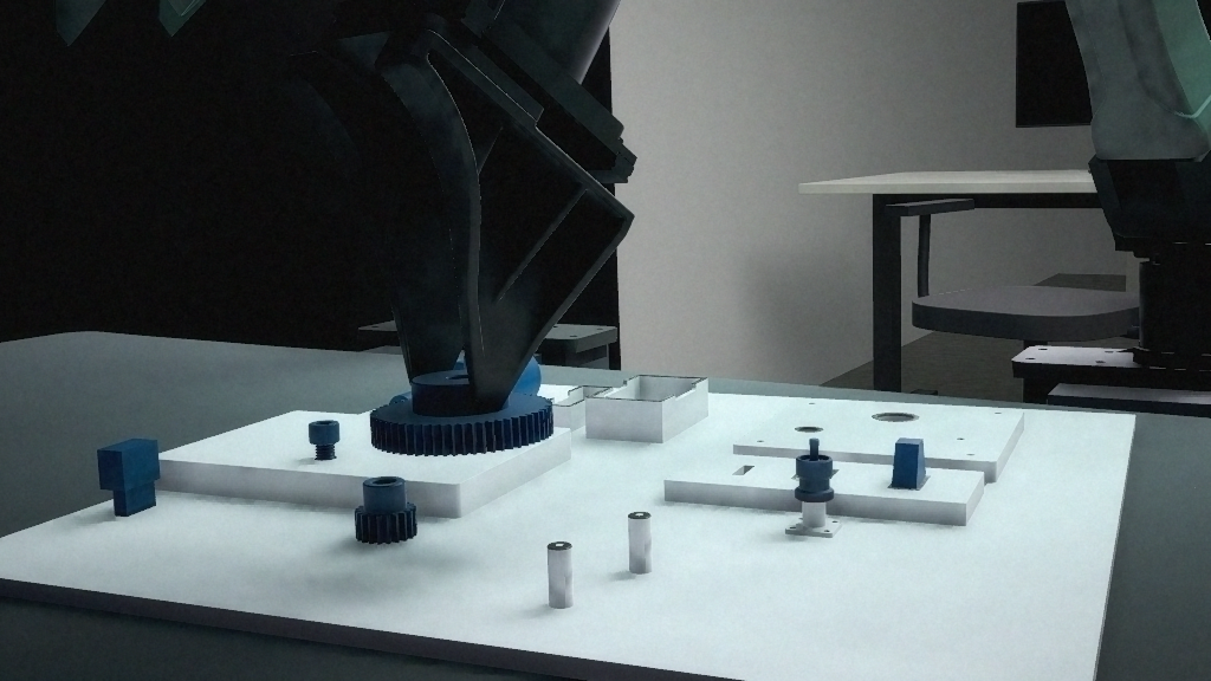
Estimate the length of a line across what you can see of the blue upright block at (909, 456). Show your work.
Actual size ≈ 1.9 cm
Edges: (908, 488), (911, 438)
Size in pixels = sqrt((911 - 908)^2 + (488 - 438)^2) = 50 px
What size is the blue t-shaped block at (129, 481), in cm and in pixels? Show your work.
Actual size ≈ 3.0 cm
Edges: (126, 439), (132, 514)
Size in pixels = sqrt((132 - 126)^2 + (514 - 439)^2) = 75 px
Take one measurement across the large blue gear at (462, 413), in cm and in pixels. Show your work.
Actual size ≈ 6.2 cm
Edges: (370, 413), (553, 413)
Size in pixels = 553 - 370 = 183 px
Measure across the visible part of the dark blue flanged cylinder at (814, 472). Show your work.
Actual size ≈ 2.3 cm
Edges: (814, 437), (814, 502)
Size in pixels = 502 - 437 = 65 px
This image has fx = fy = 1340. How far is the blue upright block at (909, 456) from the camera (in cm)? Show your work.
Distance = focal length * actual size / size in pixels = 1340 * 1.9 / 50 = 50.9 cm
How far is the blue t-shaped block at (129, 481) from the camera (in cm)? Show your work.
Distance = focal length * actual size / size in pixels = 1340 * 3.0 / 75 = 53.6 cm
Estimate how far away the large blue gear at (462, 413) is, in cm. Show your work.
Distance = focal length * actual size / size in pixels = 1340 * 6.2 / 183 = 45.4 cm
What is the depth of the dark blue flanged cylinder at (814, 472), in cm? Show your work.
Distance = focal length * actual size / size in pixels = 1340 * 2.3 / 65 = 47.4 cm
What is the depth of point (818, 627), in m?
0.386
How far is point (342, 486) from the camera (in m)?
0.528
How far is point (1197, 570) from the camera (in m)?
0.447
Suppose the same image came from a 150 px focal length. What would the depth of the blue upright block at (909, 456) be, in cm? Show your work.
Distance = focal length * actual size / size in pixels = 150 * 1.9 / 50 = 5.7 cm
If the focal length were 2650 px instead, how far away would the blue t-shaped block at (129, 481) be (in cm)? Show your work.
Distance = focal length * actual size / size in pixels = 2650 * 3.0 / 75 = 106.0 cm
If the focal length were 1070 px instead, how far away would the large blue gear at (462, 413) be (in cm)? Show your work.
Distance = focal length * actual size / size in pixels = 1070 * 6.2 / 183 = 36.3 cm
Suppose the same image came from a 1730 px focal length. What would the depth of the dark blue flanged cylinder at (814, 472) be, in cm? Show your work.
Distance = focal length * actual size / size in pixels = 1730 * 2.3 / 65 = 61.2 cm
